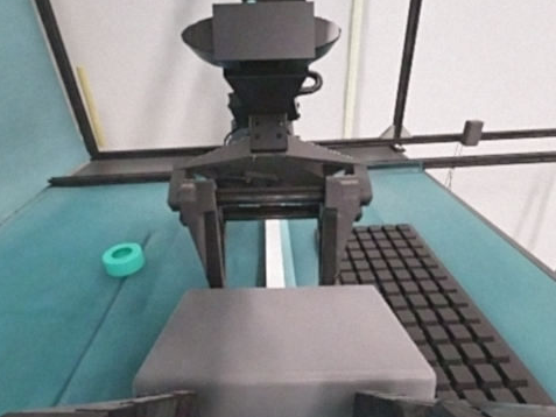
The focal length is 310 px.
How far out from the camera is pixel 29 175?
580 mm

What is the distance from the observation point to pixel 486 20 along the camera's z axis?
2.947 ft

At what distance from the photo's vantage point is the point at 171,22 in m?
0.859

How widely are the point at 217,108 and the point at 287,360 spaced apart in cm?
92.5

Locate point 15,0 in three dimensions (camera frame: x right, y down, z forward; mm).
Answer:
(-480, -378, 585)

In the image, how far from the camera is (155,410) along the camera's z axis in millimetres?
90

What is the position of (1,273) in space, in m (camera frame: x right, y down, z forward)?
(-0.341, 0.081, 0.381)

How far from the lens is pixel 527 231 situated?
4.064ft

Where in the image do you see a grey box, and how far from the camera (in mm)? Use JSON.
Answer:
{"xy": [344, 344], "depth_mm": 149}

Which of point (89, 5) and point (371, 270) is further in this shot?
point (89, 5)

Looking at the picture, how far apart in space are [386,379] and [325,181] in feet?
0.452

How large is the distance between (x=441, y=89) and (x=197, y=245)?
101.6 cm

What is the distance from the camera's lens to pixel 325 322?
0.168m

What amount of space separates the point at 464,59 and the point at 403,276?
899 millimetres

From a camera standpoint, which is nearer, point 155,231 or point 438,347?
point 438,347

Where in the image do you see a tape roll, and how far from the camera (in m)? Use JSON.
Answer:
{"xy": [125, 260], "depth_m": 0.362}

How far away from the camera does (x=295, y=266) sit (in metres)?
0.377

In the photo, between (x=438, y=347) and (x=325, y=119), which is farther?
(x=325, y=119)

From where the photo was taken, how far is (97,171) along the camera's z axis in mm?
700
